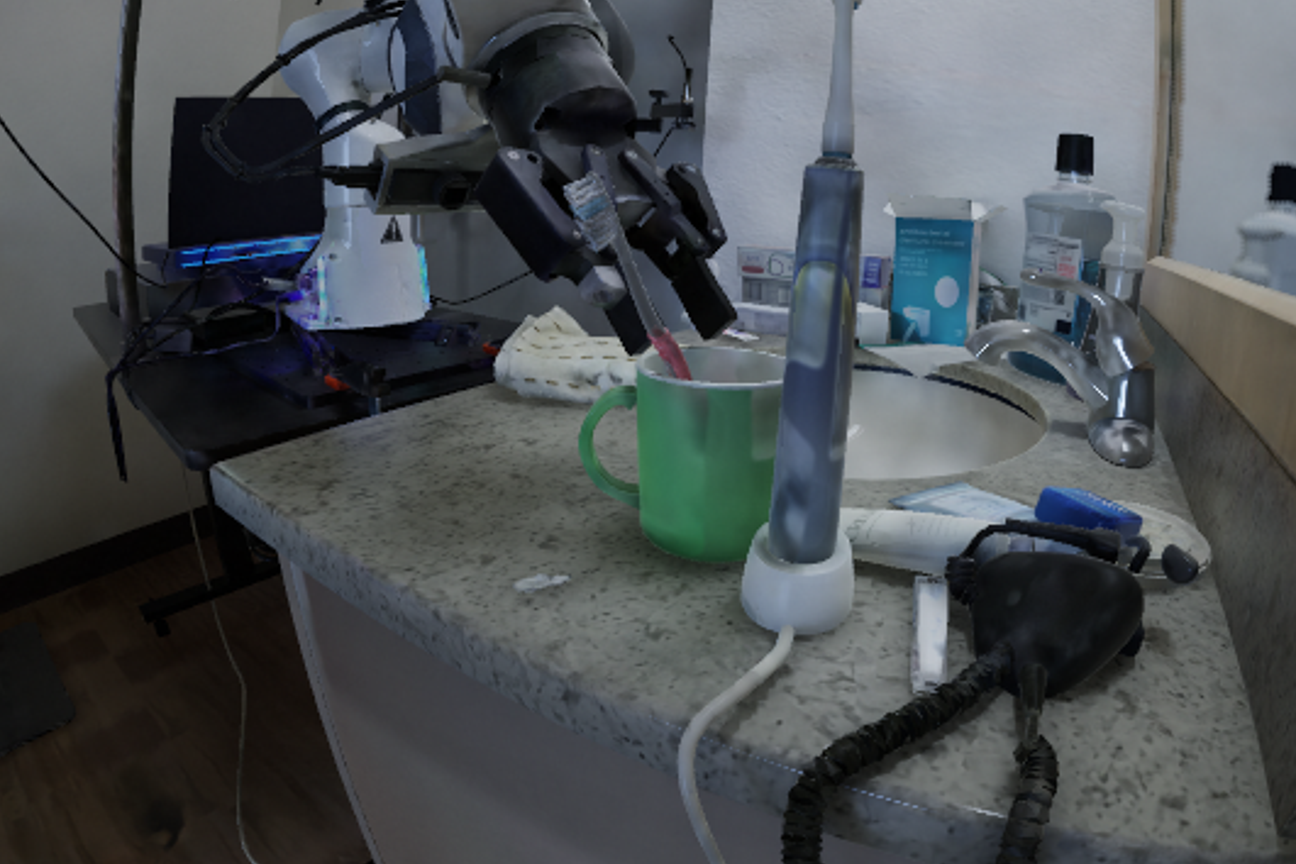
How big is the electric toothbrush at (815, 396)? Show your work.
Actual span: about 15.2 cm
Edge pixels: (799, 563), (839, 158)
Span in pixels = sqrt((839 - 799)^2 + (563 - 158)^2) = 407 px
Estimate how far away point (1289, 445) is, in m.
0.228
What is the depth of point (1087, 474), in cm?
44.5
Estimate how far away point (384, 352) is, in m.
0.798
